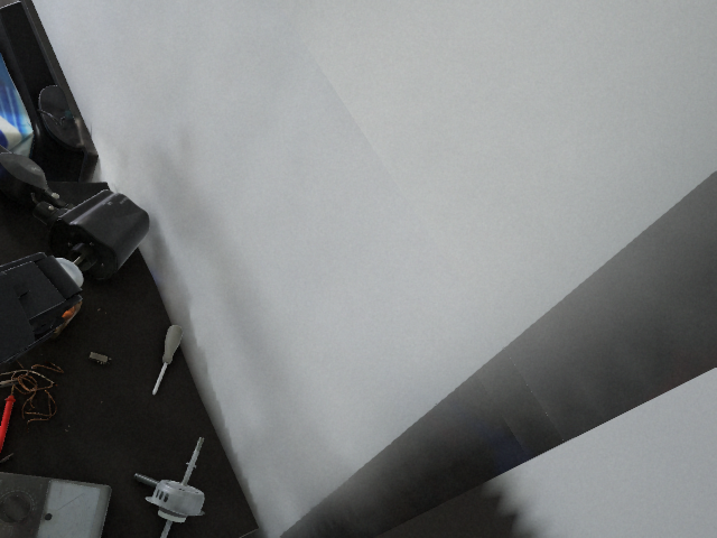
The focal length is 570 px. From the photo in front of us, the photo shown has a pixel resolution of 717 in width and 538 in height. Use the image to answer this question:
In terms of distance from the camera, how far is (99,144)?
4.113ft

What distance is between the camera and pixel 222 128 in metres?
0.879

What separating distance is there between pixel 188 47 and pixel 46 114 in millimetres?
524

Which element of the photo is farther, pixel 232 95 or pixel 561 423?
pixel 232 95

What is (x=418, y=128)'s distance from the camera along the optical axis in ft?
1.972

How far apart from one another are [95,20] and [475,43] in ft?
3.132

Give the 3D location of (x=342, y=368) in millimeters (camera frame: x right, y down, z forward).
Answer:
(-21, 130, 751)

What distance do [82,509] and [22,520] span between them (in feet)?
0.233

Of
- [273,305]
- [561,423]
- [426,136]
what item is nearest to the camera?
[561,423]

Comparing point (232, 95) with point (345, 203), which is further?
point (232, 95)

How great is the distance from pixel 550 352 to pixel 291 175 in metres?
0.415

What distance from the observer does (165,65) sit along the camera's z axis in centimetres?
98.4

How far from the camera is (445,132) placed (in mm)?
577

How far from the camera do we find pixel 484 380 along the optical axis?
58.5 cm

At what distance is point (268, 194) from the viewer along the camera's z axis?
816 mm

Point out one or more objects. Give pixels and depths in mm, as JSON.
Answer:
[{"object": "silver motor", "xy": [192, 498], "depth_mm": 837}, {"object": "light grey screwdriver", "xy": [174, 342], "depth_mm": 1032}]

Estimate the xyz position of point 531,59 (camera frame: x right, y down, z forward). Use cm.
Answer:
(15.1, -18.3, 49.9)

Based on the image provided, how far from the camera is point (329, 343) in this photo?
2.500 feet
